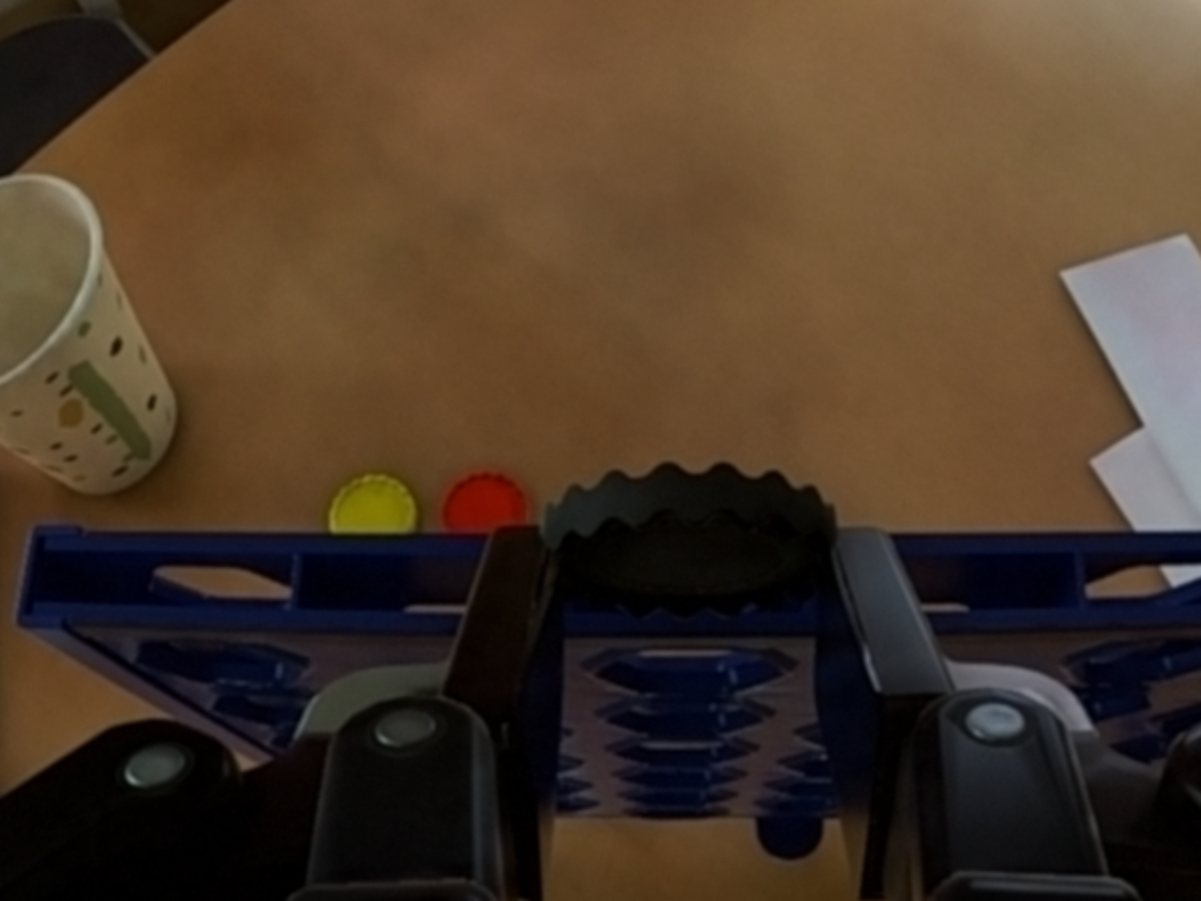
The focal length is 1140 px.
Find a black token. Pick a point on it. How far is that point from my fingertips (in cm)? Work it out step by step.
Where the fingertips would meet: at (688, 609), depth ≈ 12.5 cm
Black token: at (690, 563), depth ≈ 12.2 cm
Forward = object depth − fingertip depth = 12.2 − 12.5 = -0.3 cm
Right of the fingertips ≈ 0.0 cm
Down from the fingertips ≈ -0.5 cm
Total distance = √(forward² + right² + down²) = √((-0.3)² + 0.0² + (-0.5)²) = 0.6 cm
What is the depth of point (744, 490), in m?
0.107
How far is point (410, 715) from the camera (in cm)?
8.0
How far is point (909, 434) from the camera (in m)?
0.423
